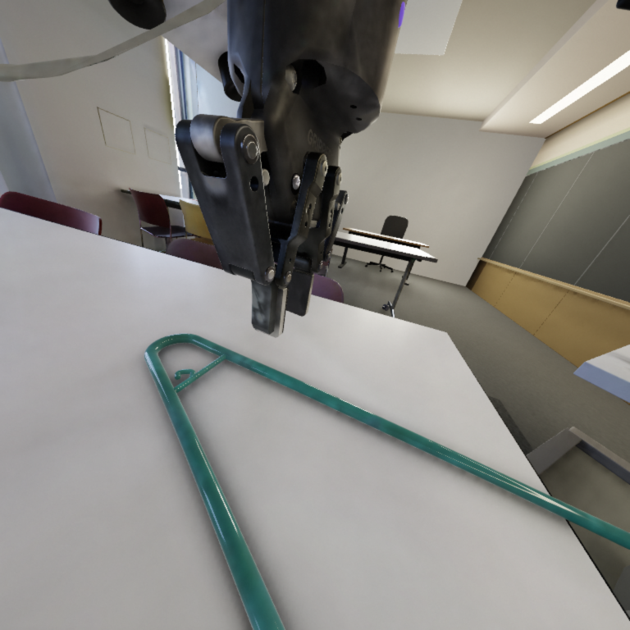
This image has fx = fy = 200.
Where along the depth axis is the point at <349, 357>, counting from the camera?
Around 230 mm.

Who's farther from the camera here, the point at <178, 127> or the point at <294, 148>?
Looks like the point at <294, 148>.

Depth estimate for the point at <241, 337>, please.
226 mm.

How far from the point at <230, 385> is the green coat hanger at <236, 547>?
Best guess: 98 mm.

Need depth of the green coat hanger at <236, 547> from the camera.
About 84 mm from the camera.

